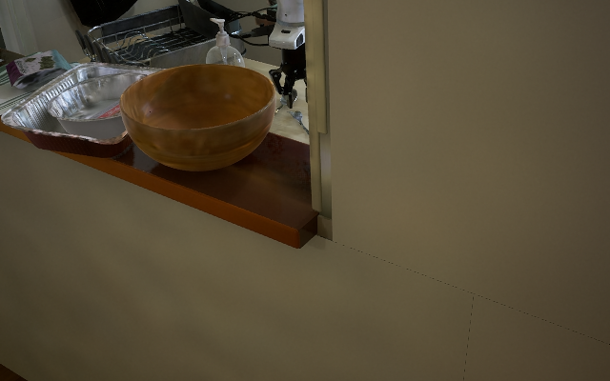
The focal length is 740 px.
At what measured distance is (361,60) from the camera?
1028mm

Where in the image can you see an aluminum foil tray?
(34, 111)

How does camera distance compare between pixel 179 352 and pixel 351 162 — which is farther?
pixel 179 352

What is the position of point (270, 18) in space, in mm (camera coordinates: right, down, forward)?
(-81, -401, 1726)

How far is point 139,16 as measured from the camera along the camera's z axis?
7.158 ft

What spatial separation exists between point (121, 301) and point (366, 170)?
0.883 m

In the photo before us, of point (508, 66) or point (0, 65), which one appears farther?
point (0, 65)

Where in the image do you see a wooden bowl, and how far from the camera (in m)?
[209, 135], 1.230 m

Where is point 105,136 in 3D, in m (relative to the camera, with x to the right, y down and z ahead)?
(-0.391, -0.105, 1.447)

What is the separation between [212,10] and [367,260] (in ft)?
3.926

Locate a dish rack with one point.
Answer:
(171,16)

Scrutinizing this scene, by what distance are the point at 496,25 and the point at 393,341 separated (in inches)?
23.86

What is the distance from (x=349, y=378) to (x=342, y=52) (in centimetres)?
65.9

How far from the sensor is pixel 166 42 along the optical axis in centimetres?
217.5

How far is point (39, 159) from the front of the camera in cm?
165.8

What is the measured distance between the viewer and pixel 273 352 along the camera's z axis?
4.937ft

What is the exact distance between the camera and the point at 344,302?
51.21 inches

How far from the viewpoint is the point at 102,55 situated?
6.466ft

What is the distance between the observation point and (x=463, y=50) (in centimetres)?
93.2
